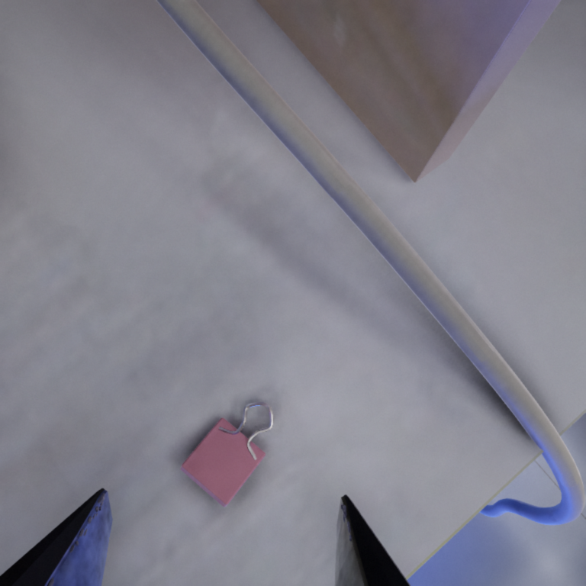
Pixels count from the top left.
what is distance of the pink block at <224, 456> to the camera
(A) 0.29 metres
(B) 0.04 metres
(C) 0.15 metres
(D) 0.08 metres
C
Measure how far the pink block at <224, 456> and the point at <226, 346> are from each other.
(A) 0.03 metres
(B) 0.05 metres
A
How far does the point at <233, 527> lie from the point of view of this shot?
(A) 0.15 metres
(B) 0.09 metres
A
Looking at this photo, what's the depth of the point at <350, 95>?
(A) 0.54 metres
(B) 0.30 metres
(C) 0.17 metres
C
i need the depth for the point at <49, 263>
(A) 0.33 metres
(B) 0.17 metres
B
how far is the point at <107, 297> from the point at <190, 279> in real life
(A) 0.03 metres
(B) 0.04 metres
A
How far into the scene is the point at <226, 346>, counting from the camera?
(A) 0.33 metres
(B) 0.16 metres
B
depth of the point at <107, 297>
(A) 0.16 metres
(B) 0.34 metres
A
